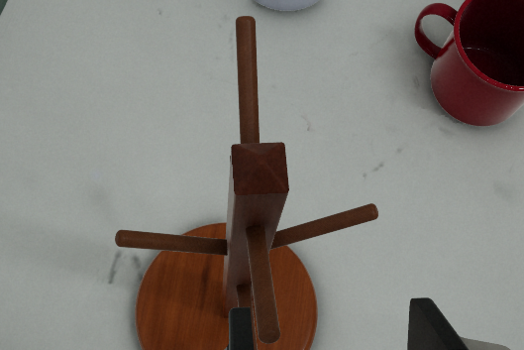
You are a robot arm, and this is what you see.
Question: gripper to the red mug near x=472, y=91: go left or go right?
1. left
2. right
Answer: 2. right

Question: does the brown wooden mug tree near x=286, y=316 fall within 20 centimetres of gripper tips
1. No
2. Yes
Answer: 1. No

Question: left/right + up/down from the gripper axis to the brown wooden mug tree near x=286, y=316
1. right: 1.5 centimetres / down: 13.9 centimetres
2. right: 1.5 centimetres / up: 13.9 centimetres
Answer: 1. right: 1.5 centimetres / down: 13.9 centimetres

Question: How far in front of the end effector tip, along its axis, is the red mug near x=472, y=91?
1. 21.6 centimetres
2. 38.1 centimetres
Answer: 2. 38.1 centimetres

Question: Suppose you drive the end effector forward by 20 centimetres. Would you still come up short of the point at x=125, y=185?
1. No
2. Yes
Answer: 2. Yes

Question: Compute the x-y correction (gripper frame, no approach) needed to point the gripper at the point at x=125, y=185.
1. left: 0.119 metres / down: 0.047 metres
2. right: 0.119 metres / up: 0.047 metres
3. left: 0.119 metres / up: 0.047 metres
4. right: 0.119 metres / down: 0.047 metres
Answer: 1. left: 0.119 metres / down: 0.047 metres

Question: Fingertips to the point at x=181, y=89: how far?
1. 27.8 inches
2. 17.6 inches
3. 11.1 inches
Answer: 2. 17.6 inches

